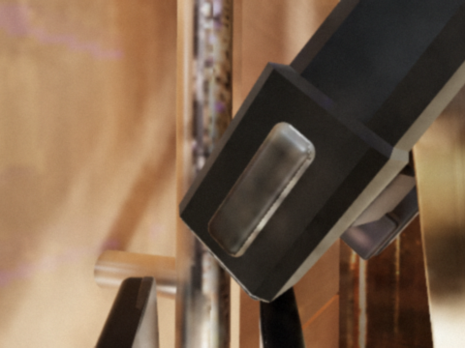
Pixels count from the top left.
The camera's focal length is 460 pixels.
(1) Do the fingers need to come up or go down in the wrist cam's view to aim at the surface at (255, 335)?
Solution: down
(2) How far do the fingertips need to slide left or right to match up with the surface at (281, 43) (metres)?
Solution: right: 0.064
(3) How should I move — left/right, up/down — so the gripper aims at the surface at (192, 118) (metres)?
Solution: left: 0.003 and up: 0.041
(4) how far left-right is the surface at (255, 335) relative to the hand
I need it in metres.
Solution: right: 0.032
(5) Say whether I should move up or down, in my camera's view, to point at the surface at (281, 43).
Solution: up
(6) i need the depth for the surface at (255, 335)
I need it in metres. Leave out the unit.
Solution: 0.445
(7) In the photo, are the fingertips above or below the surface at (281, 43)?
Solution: below
